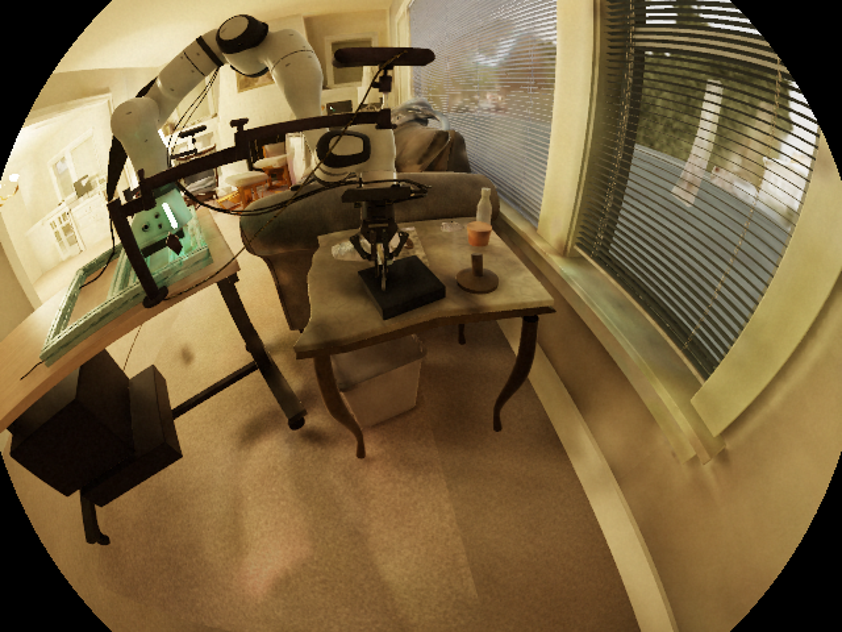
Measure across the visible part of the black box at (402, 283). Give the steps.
Real size ≈ 15.5 cm
Opposite edges: (368, 296), (432, 272)
Size in the image = sqrt((432 - 368)^2 + (296 - 272)^2) = 68 px
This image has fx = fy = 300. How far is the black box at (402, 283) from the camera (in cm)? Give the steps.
Distance = focal length * real size / size in the image = 300 * 15.5 / 68 = 68.4 cm
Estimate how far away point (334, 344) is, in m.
0.572
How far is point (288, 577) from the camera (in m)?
0.618
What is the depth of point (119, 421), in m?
0.604
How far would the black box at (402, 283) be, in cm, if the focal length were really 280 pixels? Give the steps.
Distance = focal length * real size / size in the image = 280 * 15.5 / 68 = 63.8 cm
